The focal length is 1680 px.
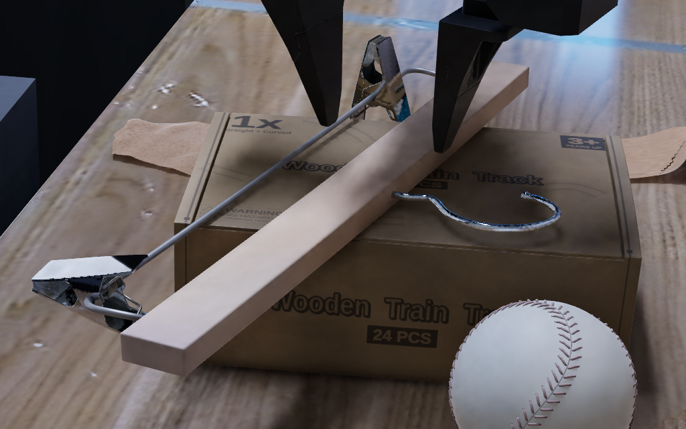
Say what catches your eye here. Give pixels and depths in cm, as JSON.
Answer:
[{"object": "tan bandage wrap", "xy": [139, 141], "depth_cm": 97.6}, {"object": "wooden trouser hanger", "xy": [376, 176], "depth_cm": 75.4}]

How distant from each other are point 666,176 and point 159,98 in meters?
0.317

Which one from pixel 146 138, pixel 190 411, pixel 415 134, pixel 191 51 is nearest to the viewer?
pixel 190 411

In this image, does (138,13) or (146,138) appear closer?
(146,138)

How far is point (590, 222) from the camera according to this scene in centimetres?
74.7

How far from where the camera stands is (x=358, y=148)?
815 millimetres

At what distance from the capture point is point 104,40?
2.704 meters

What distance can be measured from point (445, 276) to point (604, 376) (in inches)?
4.19

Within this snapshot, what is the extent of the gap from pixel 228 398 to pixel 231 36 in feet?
1.592

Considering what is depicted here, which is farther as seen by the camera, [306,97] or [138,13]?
[138,13]

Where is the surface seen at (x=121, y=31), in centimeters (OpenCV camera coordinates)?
(-35.4, -29.3, 269.3)

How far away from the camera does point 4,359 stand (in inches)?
29.67

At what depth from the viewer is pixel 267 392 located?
0.737 metres

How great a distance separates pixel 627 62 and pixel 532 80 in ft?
0.271

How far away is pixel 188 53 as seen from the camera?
113.4cm

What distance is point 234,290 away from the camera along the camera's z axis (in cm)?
64.8

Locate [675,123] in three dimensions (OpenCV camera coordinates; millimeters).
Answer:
(208, -57, 1055)

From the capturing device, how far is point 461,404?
660mm
